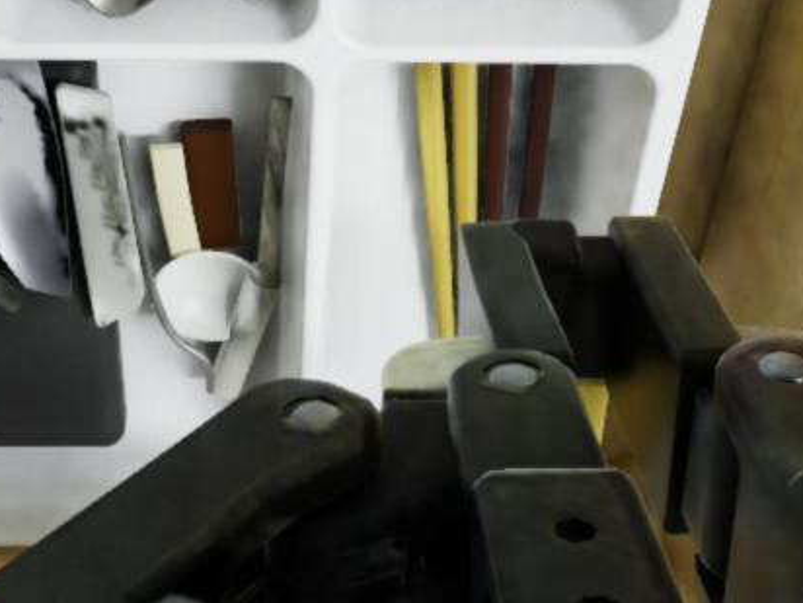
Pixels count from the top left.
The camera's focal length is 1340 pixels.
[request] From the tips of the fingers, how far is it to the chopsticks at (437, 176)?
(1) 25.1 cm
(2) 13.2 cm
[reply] 1
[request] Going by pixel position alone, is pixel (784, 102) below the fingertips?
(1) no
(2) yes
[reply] 1
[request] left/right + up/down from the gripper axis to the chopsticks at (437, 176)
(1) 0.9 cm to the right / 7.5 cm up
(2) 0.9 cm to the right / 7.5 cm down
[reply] 2
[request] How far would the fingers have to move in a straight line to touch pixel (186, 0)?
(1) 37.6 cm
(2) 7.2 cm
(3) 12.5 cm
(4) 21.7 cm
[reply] 4
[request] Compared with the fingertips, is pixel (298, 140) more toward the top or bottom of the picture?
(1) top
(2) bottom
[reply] 1
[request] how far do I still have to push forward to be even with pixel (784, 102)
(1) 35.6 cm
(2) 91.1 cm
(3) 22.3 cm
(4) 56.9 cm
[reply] 3
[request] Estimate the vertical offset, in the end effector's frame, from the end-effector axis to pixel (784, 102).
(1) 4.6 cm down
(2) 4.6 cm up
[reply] 1
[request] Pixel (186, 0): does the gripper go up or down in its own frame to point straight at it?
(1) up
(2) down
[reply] 2
